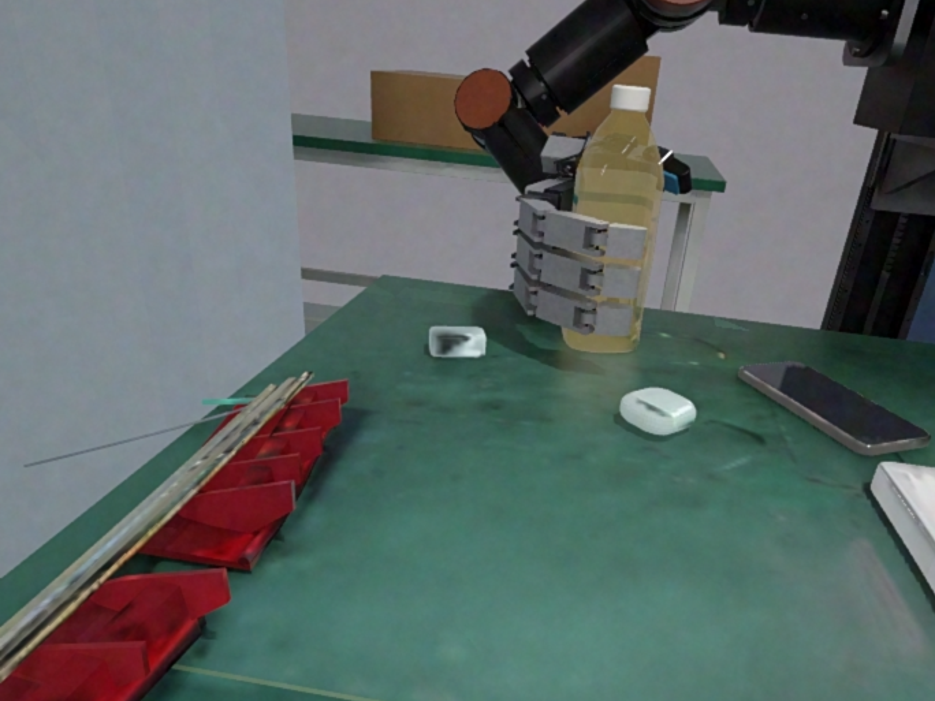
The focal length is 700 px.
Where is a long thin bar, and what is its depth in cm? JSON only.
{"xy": [60, 614], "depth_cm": 27.6}
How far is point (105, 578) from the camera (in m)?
0.298
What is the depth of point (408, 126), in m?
2.018
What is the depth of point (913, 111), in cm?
86.7
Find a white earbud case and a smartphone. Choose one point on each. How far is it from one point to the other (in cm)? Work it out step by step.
White earbud case: pixel (639, 411), depth ≈ 52.3 cm
Smartphone: pixel (829, 414), depth ≈ 56.8 cm
Offset across the image ≈ 16.2 cm
Depth offset = 56.8 - 52.3 = 4.5 cm
Total distance = √(offset across the image² + depth offset²) = √(16.2² + 4.5²) = 16.8 cm
